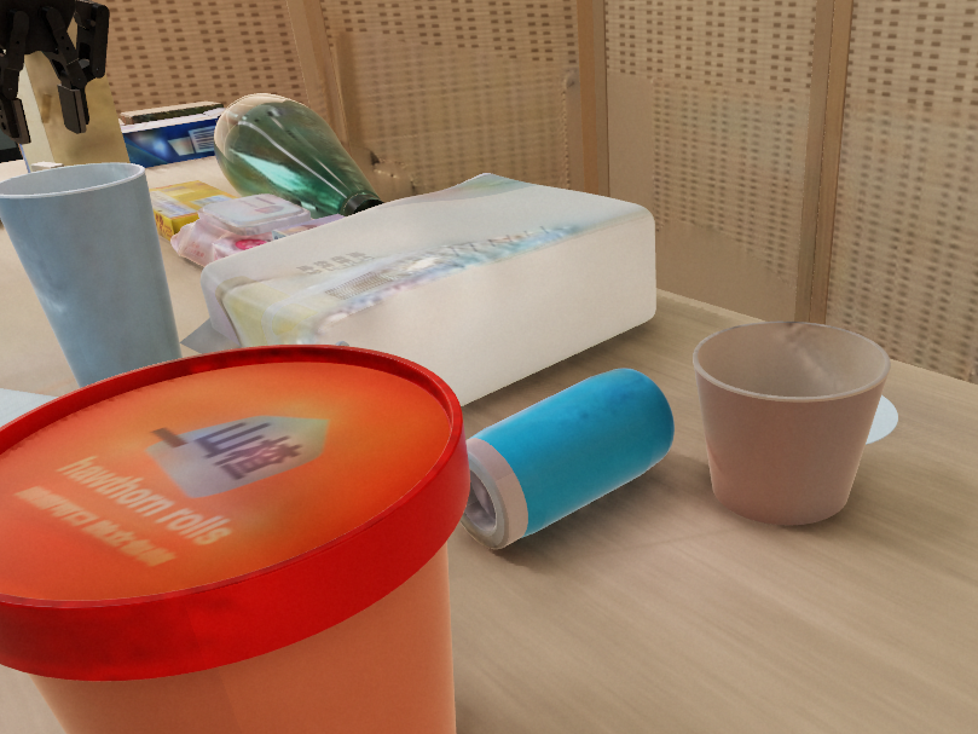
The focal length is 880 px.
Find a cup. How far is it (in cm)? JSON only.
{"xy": [771, 449], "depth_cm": 33.6}
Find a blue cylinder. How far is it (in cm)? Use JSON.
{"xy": [603, 421], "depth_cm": 35.7}
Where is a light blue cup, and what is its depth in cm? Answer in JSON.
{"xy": [79, 283], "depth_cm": 45.1}
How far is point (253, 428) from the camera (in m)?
0.214
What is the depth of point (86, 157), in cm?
88.3
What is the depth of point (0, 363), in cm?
55.6
